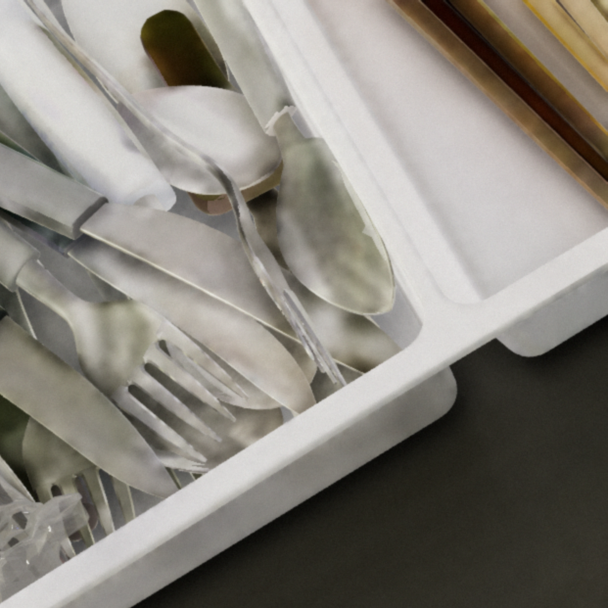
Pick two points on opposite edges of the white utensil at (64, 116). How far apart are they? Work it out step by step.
True size ≈ 2.2 cm
Edges: (40, 137), (99, 89)
Apparent size = √((99 - 40)² + (137 - 89)²) = 76 px
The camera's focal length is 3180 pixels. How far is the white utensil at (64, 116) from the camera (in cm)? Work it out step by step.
Depth = focal length · true size / apparent size = 3180 · 2.2 / 76 = 92.1 cm
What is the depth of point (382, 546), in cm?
81.7
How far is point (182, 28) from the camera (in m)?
0.906
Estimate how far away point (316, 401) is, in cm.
82.7
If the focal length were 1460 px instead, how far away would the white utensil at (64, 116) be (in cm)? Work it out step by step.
Depth = focal length · true size / apparent size = 1460 · 2.2 / 76 = 42.3 cm
